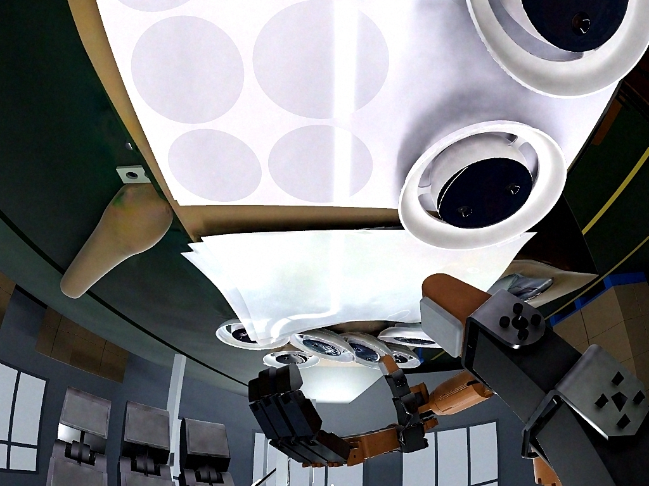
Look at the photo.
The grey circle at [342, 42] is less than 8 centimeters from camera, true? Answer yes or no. no
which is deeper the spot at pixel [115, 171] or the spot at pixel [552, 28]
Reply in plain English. The spot at pixel [115, 171] is farther.
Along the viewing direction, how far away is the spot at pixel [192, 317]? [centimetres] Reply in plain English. I'd say 64.8 centimeters.
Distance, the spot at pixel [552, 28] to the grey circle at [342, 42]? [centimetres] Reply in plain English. It's about 12.0 centimeters.
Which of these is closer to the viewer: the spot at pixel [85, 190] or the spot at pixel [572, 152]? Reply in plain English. The spot at pixel [572, 152], I think.
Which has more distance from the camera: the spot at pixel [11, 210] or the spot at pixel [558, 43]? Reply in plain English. The spot at pixel [11, 210], by depth.
